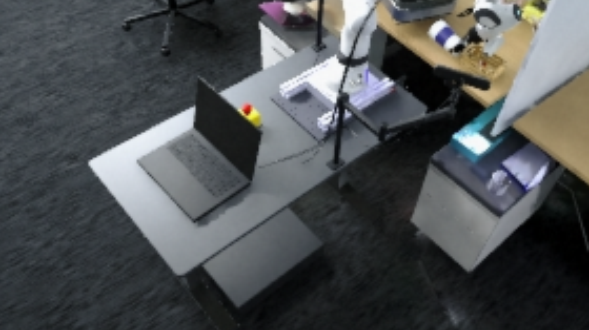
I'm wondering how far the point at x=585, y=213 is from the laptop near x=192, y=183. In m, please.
Close to 2.06 meters.

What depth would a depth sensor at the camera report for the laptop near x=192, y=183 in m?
About 1.93 meters.

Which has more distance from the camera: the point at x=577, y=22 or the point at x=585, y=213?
The point at x=585, y=213, by depth.

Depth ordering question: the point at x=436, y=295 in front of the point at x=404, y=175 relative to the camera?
Yes

